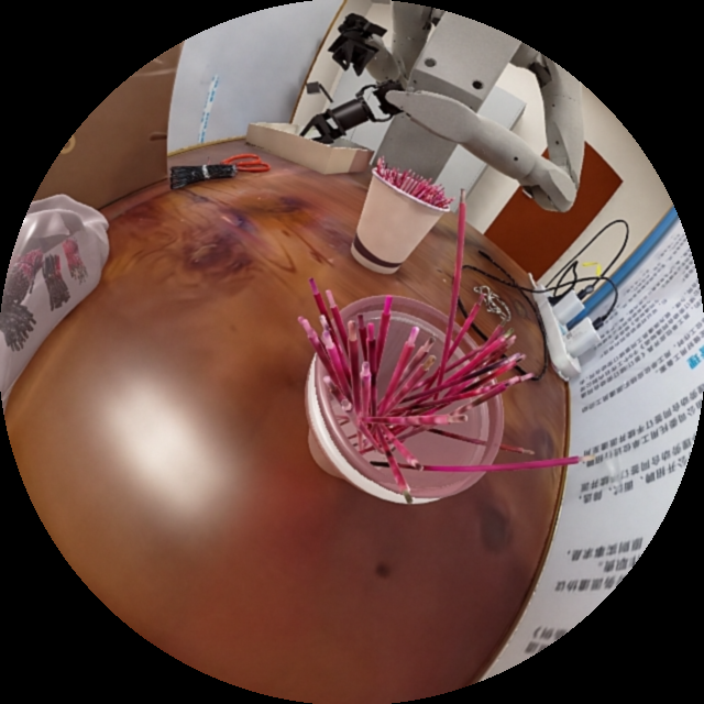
**Need depth of the white usb charger at (580, 341) from the camera.**
231 mm

**Nearer to camera: pixel (609, 387), or the white power strip at (571, 364)?**
pixel (609, 387)

**Which is nearer to the camera, would you say: the pink wires at (365, 420) or pixel (307, 200)?**
the pink wires at (365, 420)

